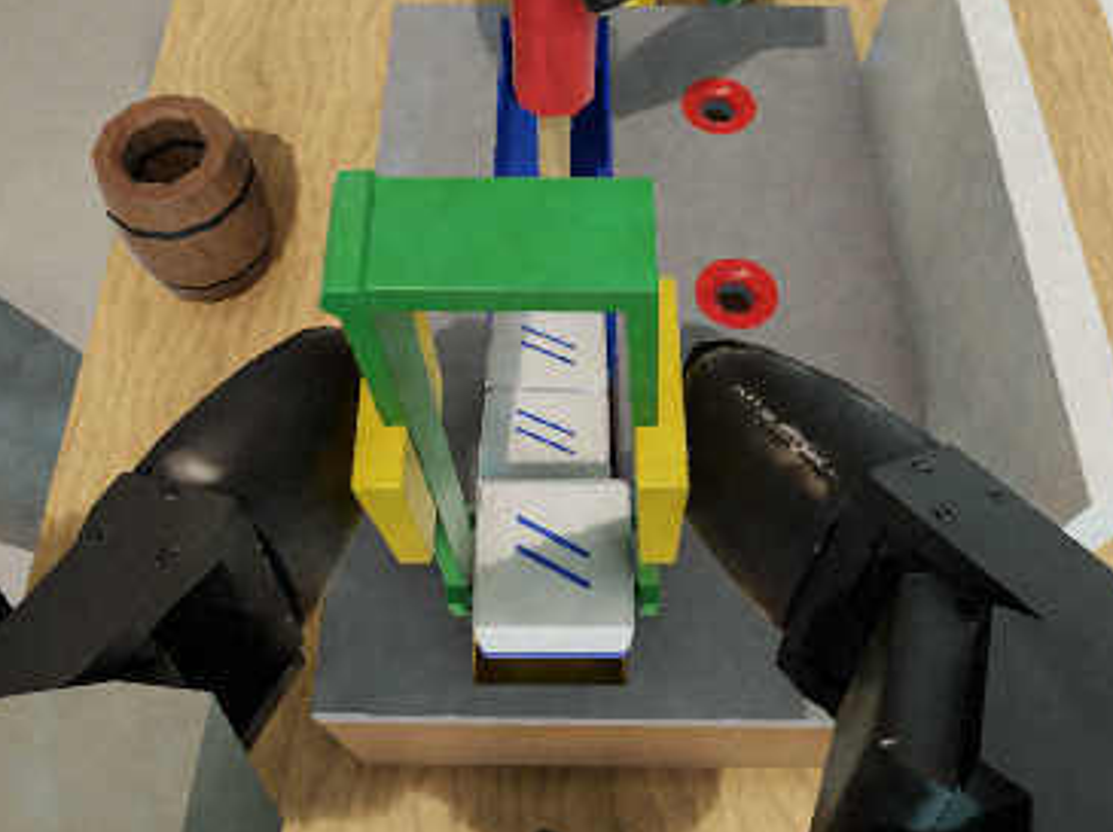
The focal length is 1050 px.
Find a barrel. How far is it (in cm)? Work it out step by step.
Pixel: (184, 169)
Opposite edges: (151, 97), (219, 301)
Size in pixels = sqrt((219 - 151)^2 + (301 - 97)^2) = 215 px
Physical size: about 6.1 cm
Depth = focal length * physical size / size in pixels = 1050 * 6.1 / 215 = 29.8 cm
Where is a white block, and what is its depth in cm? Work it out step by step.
Pixel: (535, 553)
Opposite edges: (553, 481), (553, 657)
Size in pixels = 657 - 481 = 176 px
Physical size: about 2.9 cm
Depth = focal length * physical size / size in pixels = 1050 * 2.9 / 176 = 17.3 cm
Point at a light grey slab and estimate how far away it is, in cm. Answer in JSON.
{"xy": [1029, 324], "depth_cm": 17.7}
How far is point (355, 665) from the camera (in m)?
0.20
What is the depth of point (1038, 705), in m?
0.07
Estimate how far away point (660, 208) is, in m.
0.25
